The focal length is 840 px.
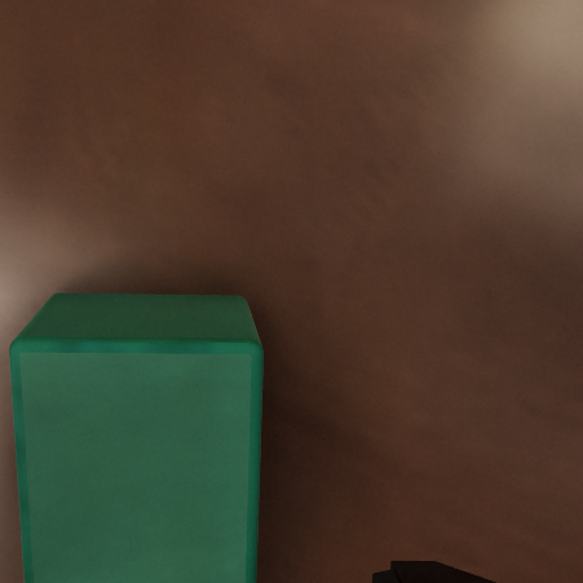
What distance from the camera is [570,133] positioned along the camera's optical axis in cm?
12.4

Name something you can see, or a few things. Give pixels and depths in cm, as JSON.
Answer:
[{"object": "green block", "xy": [182, 419], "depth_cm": 9.6}]

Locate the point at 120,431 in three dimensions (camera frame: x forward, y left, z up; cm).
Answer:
(9.5, 2.0, -1.6)

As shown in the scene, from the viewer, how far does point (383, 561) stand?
134 millimetres

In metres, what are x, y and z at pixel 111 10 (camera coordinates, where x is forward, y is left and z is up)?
(0.115, 0.024, 0.037)

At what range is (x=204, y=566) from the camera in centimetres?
10.0

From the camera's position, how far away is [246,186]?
12.1 centimetres

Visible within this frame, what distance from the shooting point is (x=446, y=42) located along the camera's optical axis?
12.0cm

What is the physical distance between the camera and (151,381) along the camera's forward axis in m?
0.095

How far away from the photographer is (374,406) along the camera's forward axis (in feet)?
0.423

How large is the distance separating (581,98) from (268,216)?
4.5 centimetres

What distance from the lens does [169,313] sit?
10.8 centimetres
